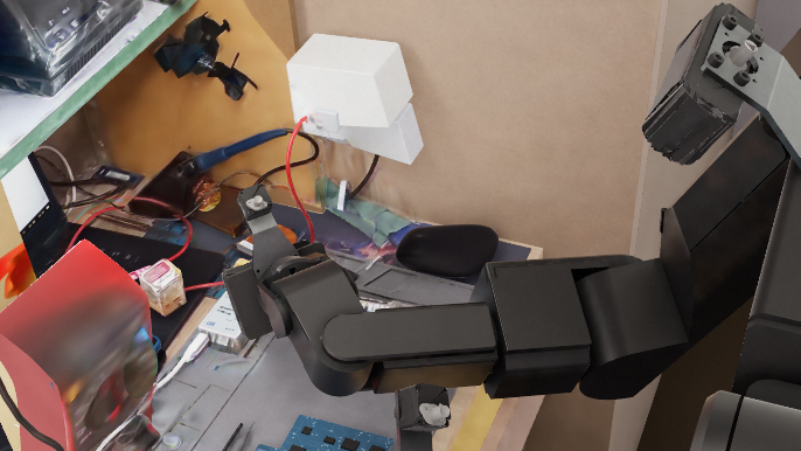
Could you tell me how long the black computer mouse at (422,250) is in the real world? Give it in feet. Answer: Approx. 0.4ft.
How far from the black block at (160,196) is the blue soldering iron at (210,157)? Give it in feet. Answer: Approx. 0.3ft.
